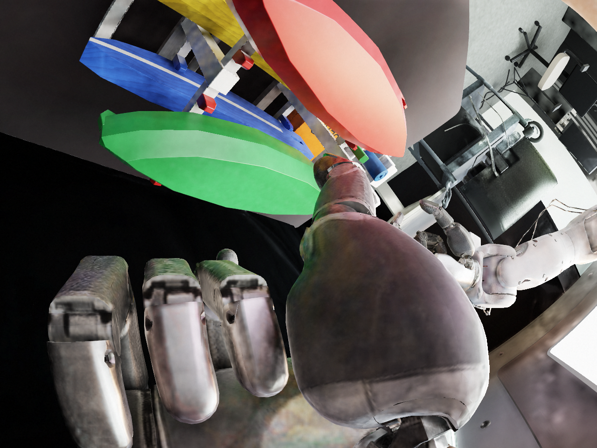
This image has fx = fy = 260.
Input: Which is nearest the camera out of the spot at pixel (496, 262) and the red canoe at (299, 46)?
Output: the red canoe at (299, 46)
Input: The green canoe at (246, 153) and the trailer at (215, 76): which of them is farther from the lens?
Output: the green canoe
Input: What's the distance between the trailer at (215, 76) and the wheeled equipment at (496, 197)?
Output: 61.3 in
